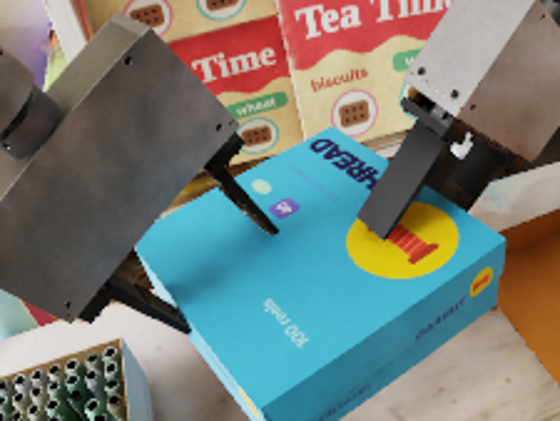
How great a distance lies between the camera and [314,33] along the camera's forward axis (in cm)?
51.8

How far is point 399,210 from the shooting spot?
0.38 meters

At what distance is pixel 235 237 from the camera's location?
1.386ft

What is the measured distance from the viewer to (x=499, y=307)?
0.53 m

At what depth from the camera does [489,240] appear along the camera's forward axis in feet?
1.23

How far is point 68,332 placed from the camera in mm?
614

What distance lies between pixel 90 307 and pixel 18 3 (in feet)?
1.95

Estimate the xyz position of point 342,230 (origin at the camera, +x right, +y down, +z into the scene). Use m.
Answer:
(0.041, 0.013, 0.408)

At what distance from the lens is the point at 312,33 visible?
0.52m

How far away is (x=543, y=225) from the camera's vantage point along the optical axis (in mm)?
568

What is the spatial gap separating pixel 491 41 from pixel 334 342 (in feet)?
0.62

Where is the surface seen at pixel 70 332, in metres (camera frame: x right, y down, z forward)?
(-0.222, 0.125, 0.614)

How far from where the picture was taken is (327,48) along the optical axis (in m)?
0.53

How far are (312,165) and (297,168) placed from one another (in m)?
0.01

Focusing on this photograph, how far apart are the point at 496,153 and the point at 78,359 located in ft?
1.27

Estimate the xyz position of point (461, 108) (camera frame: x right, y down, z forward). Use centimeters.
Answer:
(9.9, -5.8, 32.7)
